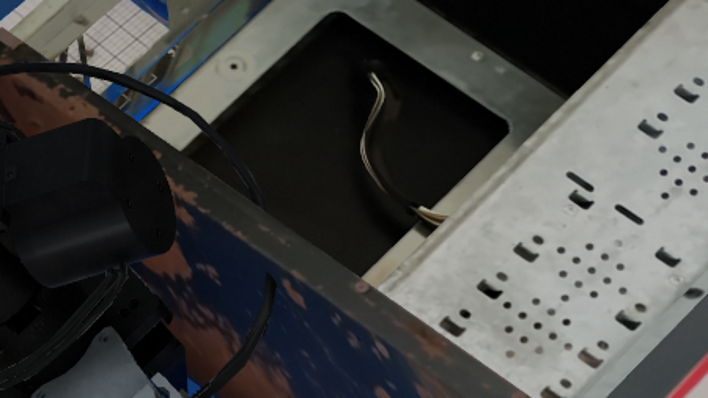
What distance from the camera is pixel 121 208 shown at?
1.985 metres

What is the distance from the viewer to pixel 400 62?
2333 mm

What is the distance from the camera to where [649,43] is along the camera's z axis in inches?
83.92

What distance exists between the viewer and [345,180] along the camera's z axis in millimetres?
2290

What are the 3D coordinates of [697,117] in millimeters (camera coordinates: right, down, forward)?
(165, -39, 2105)

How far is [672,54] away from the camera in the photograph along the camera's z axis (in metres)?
2.127

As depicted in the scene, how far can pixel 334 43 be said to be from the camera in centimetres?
234.2

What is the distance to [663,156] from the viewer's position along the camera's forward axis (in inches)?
82.38

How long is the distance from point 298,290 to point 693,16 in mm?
247

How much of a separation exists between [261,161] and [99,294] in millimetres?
319

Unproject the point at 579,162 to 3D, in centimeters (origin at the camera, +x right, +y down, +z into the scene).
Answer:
(10.8, -1.7, 209.3)

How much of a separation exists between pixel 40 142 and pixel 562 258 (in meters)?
0.254

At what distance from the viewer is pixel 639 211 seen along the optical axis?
81.68 inches

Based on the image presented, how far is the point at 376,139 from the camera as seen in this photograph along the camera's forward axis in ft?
7.560

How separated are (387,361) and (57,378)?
161mm

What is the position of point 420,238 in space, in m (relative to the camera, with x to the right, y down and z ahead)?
(0.034, 0.020, 2.254)

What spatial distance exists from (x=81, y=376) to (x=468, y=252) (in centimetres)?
19.2
